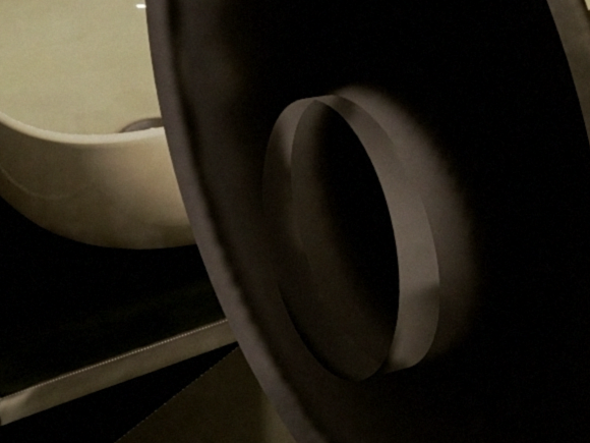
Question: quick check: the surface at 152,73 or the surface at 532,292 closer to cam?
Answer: the surface at 532,292

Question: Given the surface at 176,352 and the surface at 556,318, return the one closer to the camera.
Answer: the surface at 556,318

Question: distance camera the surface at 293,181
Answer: about 26.7 centimetres

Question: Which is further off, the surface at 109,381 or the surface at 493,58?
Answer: the surface at 109,381

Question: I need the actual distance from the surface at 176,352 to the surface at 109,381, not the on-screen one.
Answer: about 4.9 centimetres

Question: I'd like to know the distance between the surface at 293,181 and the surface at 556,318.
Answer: about 9.3 centimetres

